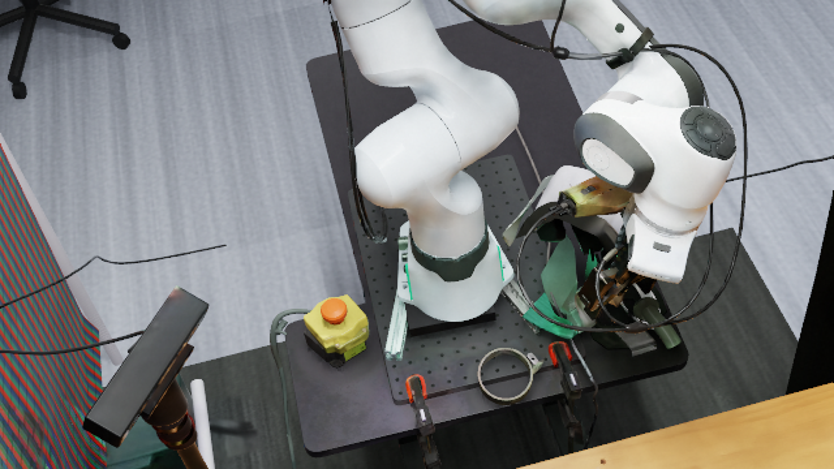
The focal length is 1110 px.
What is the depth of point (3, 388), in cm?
185.9
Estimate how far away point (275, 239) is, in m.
3.066
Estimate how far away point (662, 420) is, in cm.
257.5
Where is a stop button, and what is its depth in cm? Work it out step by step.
Location: (339, 325)
Edges: (318, 303), (354, 356)
Span in the image = sqrt((354 - 318)^2 + (356 - 303)^2) = 64 px
Real span ≈ 10.1 cm
Distance from the camera = focal length * real span / span in the image = 1110 * 10.1 / 64 = 175.2 cm
